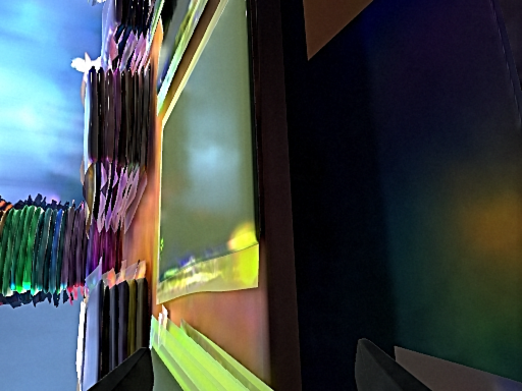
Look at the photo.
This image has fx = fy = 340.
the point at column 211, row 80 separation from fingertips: 31.8 centimetres
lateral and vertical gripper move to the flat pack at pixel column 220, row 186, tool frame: left: 3.5 centimetres, then down: 1.3 centimetres
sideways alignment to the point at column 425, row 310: right: 21.2 centimetres
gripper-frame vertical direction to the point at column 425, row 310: down
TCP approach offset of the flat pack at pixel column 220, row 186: 21.9 centimetres
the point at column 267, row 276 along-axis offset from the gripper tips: 13.8 centimetres
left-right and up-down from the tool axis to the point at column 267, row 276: right: 0.7 centimetres, then down: 5.8 centimetres
